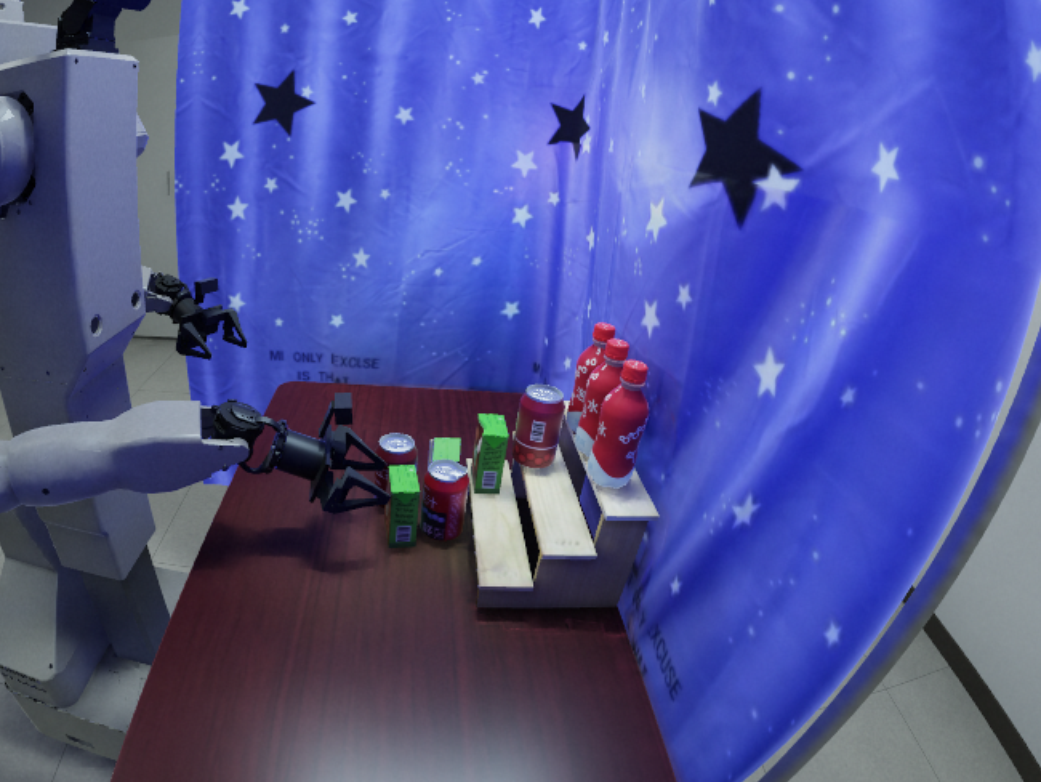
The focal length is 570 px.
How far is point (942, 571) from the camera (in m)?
0.274
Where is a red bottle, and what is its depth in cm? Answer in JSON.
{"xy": [630, 412], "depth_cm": 63.2}
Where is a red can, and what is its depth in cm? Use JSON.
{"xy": [439, 483], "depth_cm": 78.7}
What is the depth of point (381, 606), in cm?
70.6
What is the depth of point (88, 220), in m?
0.637
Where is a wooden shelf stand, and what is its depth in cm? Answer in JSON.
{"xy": [593, 576], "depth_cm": 70.3}
